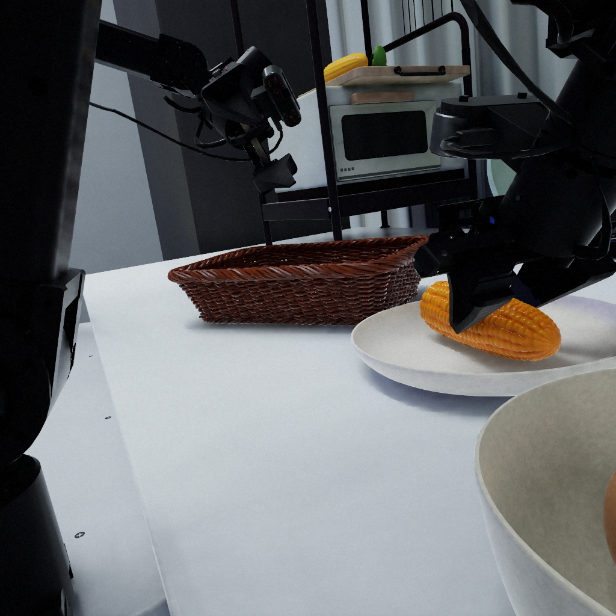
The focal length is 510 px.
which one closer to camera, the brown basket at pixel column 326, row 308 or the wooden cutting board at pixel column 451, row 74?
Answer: Should be the brown basket.
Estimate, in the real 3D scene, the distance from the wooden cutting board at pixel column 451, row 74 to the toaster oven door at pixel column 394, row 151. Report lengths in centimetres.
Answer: I'd say 19.3 centimeters.
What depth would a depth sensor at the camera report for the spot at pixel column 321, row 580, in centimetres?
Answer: It's roughly 18.8 centimeters from the lens.
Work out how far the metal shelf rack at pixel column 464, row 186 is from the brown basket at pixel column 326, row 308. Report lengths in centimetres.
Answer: I get 79.8 centimeters.
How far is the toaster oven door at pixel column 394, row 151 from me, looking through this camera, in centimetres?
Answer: 109.4 centimeters or so.
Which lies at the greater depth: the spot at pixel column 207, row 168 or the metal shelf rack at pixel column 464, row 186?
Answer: It would be the spot at pixel column 207, row 168.
